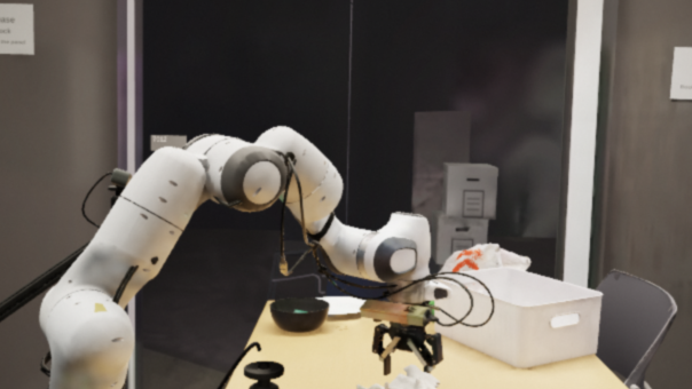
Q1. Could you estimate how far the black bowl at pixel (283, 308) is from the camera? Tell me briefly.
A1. Somewhere near 2.23 metres.

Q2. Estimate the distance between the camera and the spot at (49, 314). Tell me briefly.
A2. Roughly 1.12 metres from the viewpoint.

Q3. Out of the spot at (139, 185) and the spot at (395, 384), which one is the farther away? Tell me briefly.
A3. The spot at (395, 384) lies farther out.

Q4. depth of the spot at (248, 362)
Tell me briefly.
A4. Depth: 1.88 metres.

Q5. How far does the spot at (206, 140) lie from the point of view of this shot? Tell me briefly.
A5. The depth is 1.25 metres.

